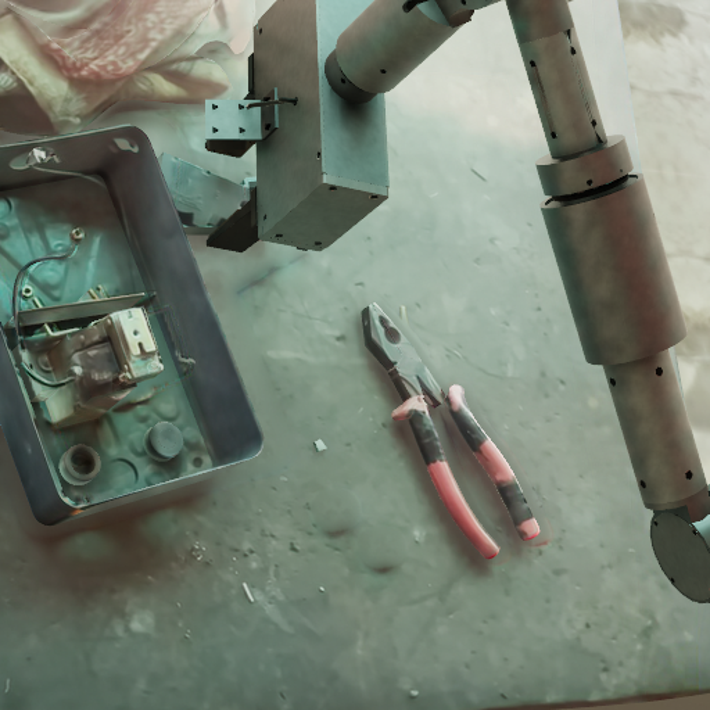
Q1. I want to know how far the red handled pliers @ (375, 333) is from the round cap @ (171, 437). (in millimetres) Don't use digits.
A1. One hundred seventy-eight millimetres

Q2. Estimate the distance from the camera to pixel (702, 480). (in millimetres) Don't use digits.
A2. One thousand seventy-two millimetres

Q3. what is distance between pixel (348, 108) and pixel (702, 480)
(in millimetres) Don't use digits.
A3. Two hundred ninety-three millimetres

Q4. At what distance from the camera does pixel (190, 354) appear in millimetres? Don't use digits.
A4. One thousand one hundred eighty-six millimetres

Q5. Does the camera see the red handled pliers @ (375, 333) at a greater distance than pixel (348, 108)?
A5. Yes

Q6. What is the distance between pixel (81, 289) and pixel (121, 15), measured point to point in millimetres? Don't use digits.
A6. One hundred eighty-one millimetres

Q7. How far back from the lens is the round cap @ (171, 437) in millimetres? Don't use digits.
A7. One thousand one hundred sixty-four millimetres

